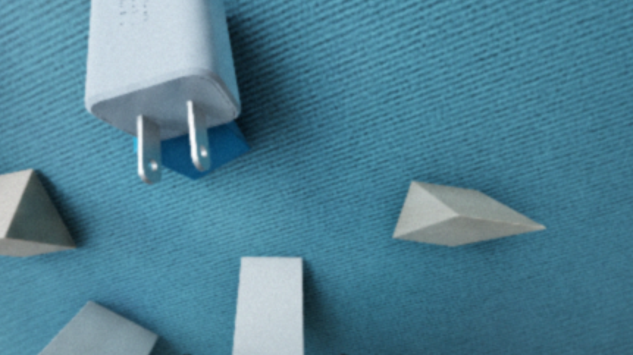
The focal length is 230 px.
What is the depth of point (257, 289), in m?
0.105
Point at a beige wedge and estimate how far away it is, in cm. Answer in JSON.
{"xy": [431, 203], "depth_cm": 8.4}
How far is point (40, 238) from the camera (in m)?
0.096
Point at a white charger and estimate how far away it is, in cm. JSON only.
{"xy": [178, 11], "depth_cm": 5.1}
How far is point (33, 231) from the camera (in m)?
0.094
